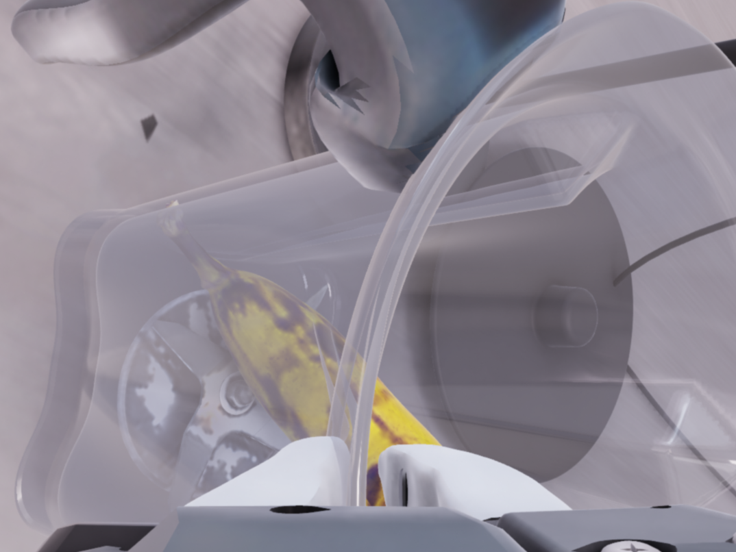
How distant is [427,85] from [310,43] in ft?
0.76

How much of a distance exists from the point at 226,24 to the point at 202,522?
0.31 meters

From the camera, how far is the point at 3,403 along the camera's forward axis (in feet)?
0.92

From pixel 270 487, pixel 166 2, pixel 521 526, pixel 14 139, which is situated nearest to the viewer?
pixel 521 526

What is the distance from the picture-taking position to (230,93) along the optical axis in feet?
1.12

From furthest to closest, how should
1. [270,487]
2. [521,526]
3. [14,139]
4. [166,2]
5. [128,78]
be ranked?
1. [128,78]
2. [14,139]
3. [166,2]
4. [270,487]
5. [521,526]

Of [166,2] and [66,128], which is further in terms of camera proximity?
[66,128]

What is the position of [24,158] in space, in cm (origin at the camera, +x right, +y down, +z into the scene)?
(-11.3, -3.9, 28.6)

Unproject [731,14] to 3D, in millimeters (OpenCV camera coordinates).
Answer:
(270, -194, 648)

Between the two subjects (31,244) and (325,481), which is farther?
(31,244)

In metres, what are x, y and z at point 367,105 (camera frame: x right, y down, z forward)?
(0.000, -0.026, 0.135)

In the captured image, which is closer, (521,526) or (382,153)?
(521,526)

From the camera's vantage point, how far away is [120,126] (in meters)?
0.31

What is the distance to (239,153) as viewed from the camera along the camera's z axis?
0.34 metres

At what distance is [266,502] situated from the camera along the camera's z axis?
0.10 m

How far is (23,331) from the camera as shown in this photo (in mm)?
286

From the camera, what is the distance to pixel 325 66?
0.14 metres

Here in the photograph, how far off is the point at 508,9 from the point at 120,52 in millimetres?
90

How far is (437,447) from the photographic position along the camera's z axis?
12.7cm

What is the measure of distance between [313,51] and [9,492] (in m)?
0.20

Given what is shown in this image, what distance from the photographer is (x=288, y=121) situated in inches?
14.10

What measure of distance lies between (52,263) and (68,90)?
0.06 metres
